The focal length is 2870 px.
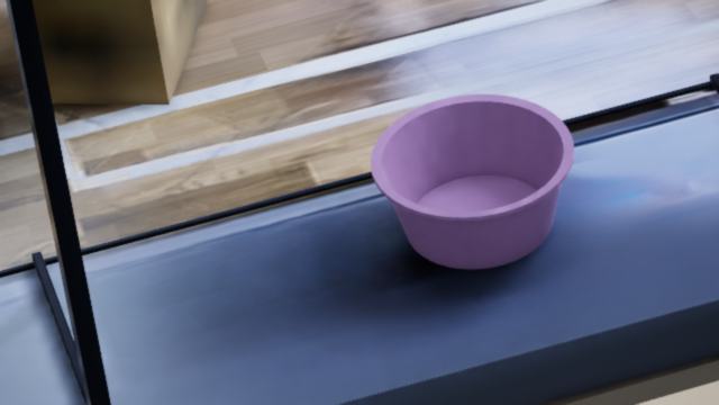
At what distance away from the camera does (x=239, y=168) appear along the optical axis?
4.82m

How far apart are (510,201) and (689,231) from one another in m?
0.29

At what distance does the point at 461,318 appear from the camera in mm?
4275

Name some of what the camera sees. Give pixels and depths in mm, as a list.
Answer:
- pink basin (440,171): 4526 mm

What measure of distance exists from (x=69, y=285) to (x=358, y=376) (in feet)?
1.71

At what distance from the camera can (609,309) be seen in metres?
4.25

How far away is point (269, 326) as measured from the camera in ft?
14.15

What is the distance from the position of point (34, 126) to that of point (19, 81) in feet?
4.56

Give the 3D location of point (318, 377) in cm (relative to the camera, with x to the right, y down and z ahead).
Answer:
(-6.0, 25.6, 420.4)

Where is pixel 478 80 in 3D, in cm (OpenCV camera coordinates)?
(20.5, -21.1, 495.0)

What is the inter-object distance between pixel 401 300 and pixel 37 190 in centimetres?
80.9

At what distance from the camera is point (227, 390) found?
420.3 centimetres

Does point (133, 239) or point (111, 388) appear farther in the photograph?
point (133, 239)

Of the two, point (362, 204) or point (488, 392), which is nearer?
point (488, 392)

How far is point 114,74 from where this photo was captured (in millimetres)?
4974

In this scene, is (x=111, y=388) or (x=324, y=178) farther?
(x=324, y=178)

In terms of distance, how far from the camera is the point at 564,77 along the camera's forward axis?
16.175ft

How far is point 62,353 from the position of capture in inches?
170.00
